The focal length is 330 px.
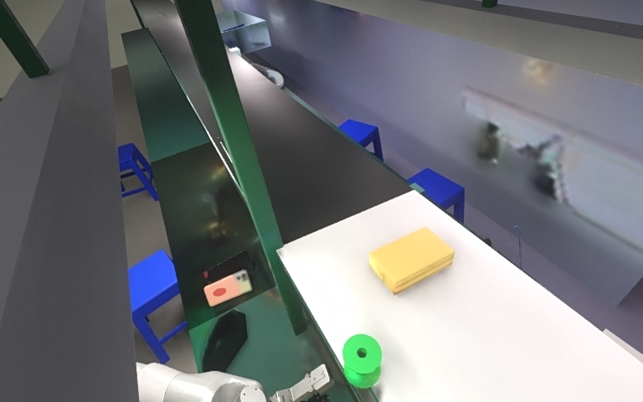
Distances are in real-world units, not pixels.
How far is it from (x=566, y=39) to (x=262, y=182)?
659 millimetres

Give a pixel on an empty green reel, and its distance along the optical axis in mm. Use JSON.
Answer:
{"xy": [356, 367], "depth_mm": 559}

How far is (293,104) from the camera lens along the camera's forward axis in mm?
1609

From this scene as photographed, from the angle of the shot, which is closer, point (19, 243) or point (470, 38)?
point (19, 243)

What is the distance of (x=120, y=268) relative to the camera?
24.1cm

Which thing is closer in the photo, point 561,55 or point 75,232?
point 75,232

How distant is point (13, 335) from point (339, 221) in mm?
797

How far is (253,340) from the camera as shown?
1165 millimetres

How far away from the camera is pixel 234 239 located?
1.544 m

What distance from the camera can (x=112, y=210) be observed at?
289 millimetres

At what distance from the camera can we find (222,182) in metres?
1.897

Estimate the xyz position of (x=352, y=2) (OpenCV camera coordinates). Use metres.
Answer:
(0.110, -0.695, 1.153)

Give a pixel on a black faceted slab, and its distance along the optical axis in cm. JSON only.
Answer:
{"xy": [227, 327], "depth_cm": 118.5}

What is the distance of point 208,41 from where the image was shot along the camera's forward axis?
52.0 cm

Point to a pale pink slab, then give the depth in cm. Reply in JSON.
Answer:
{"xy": [235, 283], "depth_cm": 130.7}

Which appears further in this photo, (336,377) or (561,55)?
(336,377)

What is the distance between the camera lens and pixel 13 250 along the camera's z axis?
0.636 ft

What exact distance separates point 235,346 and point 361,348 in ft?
2.301

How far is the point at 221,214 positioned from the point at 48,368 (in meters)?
1.581

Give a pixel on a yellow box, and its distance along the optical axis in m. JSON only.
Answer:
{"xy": [398, 262], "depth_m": 0.734}

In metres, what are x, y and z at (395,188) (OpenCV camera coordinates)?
(0.231, -0.038, 1.026)
